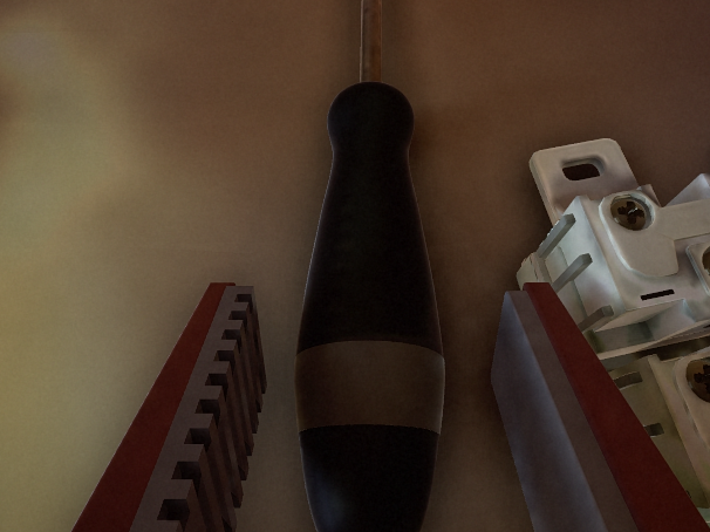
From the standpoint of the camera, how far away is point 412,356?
0.075m

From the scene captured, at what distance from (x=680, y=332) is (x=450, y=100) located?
7.1 cm

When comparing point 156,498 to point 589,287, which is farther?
point 589,287

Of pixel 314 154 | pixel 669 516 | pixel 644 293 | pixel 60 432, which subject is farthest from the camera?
pixel 314 154

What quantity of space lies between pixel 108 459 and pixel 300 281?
1.84 inches

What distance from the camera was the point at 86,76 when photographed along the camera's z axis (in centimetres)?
12.6

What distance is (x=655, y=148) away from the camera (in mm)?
115

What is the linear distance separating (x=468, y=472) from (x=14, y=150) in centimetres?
11.8

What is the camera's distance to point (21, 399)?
3.82 inches

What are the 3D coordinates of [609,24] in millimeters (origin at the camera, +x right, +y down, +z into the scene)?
(65, -61, 130)

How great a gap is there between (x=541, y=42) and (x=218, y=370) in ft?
0.374

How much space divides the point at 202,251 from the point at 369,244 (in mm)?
42

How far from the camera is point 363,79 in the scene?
11.1 centimetres

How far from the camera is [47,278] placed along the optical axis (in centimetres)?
10.6

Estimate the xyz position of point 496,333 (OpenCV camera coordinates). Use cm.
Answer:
(2.7, 1.3, 10.0)

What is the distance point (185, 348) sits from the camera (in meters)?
0.065

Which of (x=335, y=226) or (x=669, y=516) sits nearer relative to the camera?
(x=669, y=516)

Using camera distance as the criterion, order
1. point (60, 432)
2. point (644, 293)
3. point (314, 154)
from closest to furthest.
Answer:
1. point (644, 293)
2. point (60, 432)
3. point (314, 154)

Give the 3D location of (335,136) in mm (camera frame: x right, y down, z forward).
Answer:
(-4, -26, 102)

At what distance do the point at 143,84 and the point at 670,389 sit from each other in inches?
4.88

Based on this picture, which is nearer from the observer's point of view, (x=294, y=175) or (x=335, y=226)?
(x=335, y=226)

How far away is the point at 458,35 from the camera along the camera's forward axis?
12.9 cm

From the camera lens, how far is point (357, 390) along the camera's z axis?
0.072m
